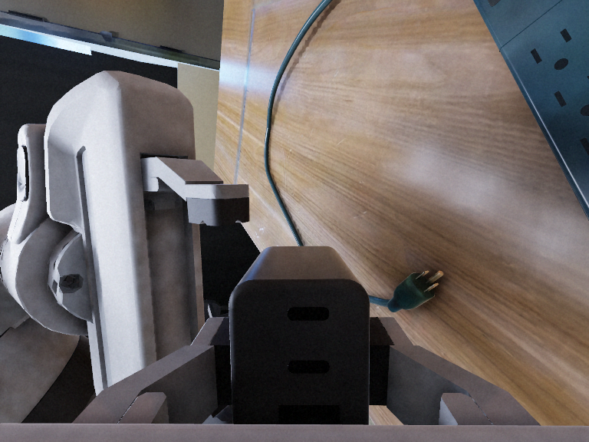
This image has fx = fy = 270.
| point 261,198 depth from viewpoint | 56.9 centimetres |
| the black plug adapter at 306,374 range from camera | 5.6 centimetres |
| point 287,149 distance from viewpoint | 45.9 centimetres |
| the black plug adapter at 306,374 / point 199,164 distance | 9.6 centimetres |
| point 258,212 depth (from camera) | 58.9 centimetres |
